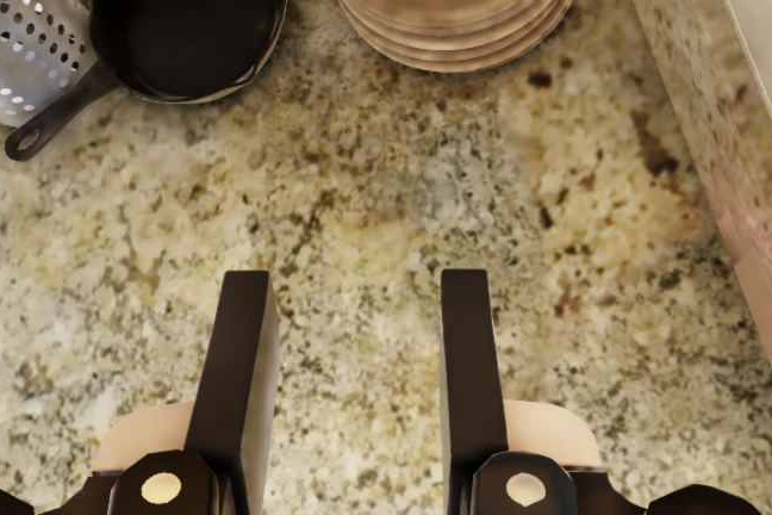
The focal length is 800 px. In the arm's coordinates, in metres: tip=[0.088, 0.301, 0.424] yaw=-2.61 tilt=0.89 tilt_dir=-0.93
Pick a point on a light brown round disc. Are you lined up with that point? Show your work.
Light brown round disc: pixel (449, 44)
Where the gripper would land if it went straight down: (465, 415)
Offset right in the picture ≈ -0.002 m
Offset up in the picture ≈ 0.248 m
Picture right, in the arm's axes = (cos(yaw), sin(yaw)) = (cos(-2.61), sin(-2.61)) = (-0.862, -0.507)
Picture up, in the arm's axes = (-sin(yaw), cos(yaw)) = (0.507, -0.862)
Move = offset right · picture right + offset up · picture up = -0.002 · (-0.862, -0.507) + 0.248 · (0.507, -0.862) = (0.127, -0.213) m
Goal = tip + move = (0.088, 0.301) + (0.127, -0.213) = (0.215, 0.088) m
Distance to move = √(0.127² + (-0.213)²) = 0.248 m
Lined up (within 0.02 m)? 0.248 ≥ 0.02, so no
